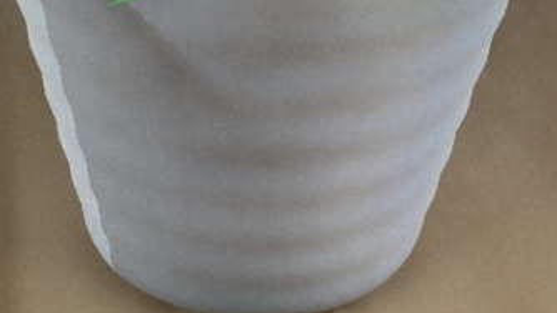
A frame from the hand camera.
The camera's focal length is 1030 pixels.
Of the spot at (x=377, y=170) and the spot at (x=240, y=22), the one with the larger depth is the spot at (x=377, y=170).
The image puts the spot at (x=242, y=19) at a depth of 6.2 inches.
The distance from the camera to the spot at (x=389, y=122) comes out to 7.1 inches.
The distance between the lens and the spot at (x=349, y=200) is 7.5 inches.
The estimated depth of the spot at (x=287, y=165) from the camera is 7.1 inches.
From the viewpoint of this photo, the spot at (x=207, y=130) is 6.9 inches away.
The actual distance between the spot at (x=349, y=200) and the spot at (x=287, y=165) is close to 0.7 inches.
